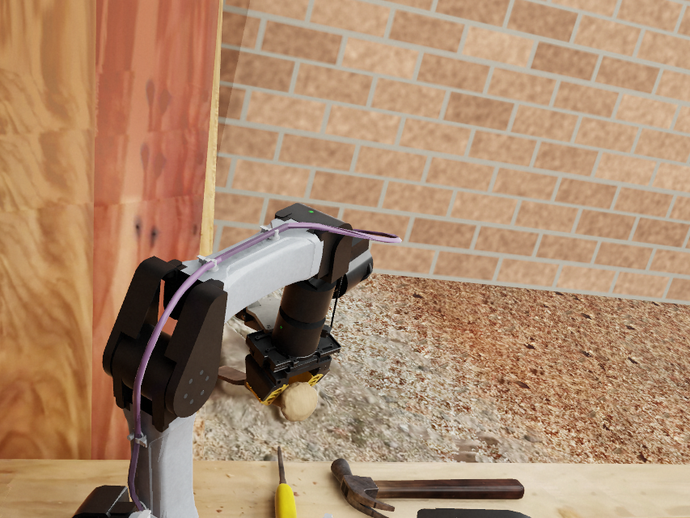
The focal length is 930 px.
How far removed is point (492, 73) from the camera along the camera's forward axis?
279.6cm

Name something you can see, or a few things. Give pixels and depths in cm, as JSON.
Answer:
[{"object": "wooden handled chisel", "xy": [302, 396], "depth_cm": 114.0}]

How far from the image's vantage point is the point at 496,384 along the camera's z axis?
239.4 centimetres

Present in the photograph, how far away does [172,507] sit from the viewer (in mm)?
962

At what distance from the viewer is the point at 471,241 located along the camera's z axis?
301.6 cm

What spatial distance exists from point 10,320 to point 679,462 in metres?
1.60

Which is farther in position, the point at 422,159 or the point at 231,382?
the point at 422,159

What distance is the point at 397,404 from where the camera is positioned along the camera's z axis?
7.084 feet

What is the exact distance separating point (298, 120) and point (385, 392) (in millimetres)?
872

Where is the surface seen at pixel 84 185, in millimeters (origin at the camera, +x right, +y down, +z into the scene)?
(-414, -116, 1477)

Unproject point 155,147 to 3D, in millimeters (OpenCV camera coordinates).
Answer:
(-327, -192, 1607)

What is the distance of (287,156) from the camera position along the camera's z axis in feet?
8.82

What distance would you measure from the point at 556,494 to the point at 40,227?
91.8 cm

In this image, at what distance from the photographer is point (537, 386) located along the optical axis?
2.45 metres

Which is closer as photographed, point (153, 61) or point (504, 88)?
point (153, 61)

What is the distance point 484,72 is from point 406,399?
1100 mm

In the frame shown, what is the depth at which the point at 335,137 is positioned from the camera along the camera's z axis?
271.3 cm
